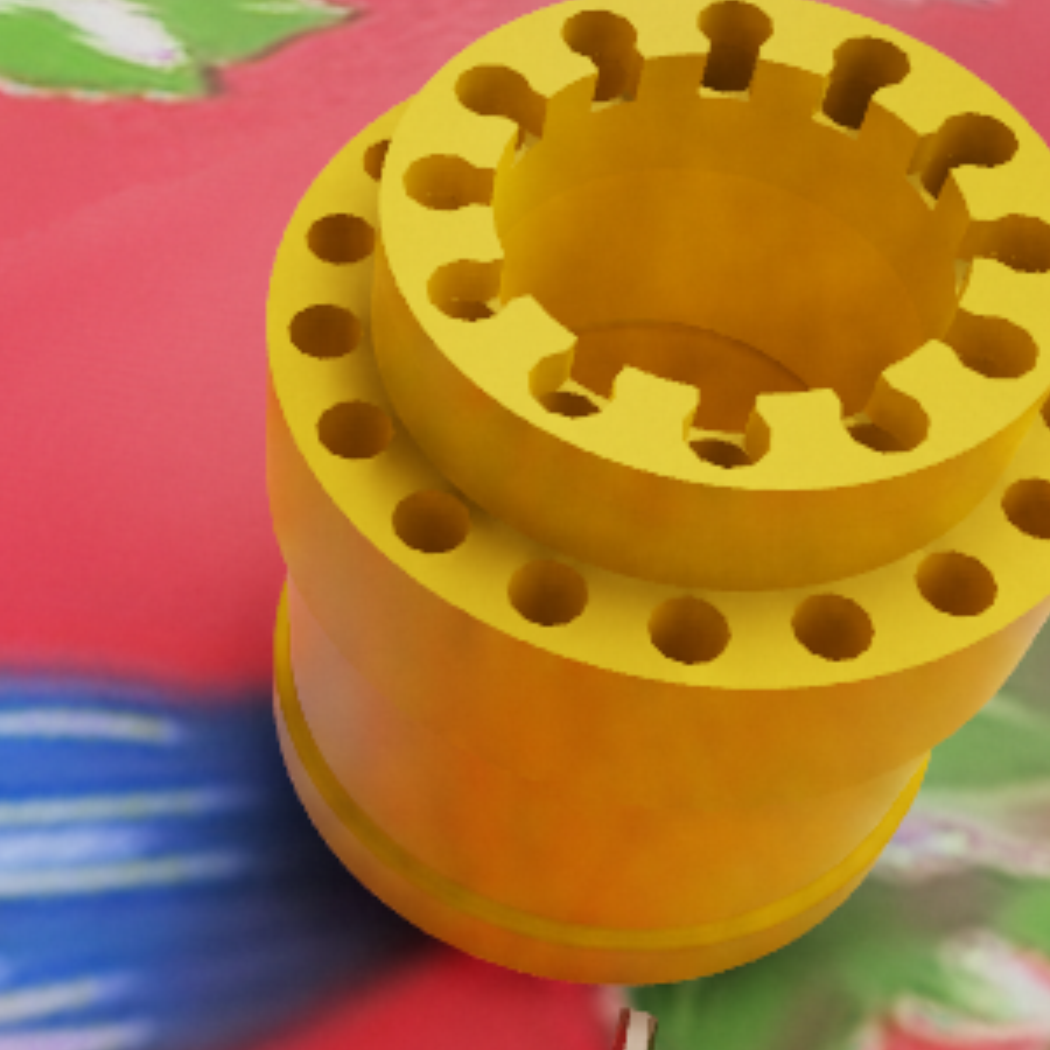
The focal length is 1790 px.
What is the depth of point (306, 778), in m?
0.130
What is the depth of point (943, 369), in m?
0.092
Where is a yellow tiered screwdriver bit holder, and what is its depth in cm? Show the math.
Pixel: (691, 285)
Endpoints: (350, 867), (930, 49)
Apparent size = sqrt((930 - 350)^2 + (867 - 49)^2) = 1003 px
Physical size ≈ 6.2 cm
Distance = focal length * physical size / apparent size = 1790 * 6.2 / 1003 = 11.1 cm
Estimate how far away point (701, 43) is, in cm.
10.4
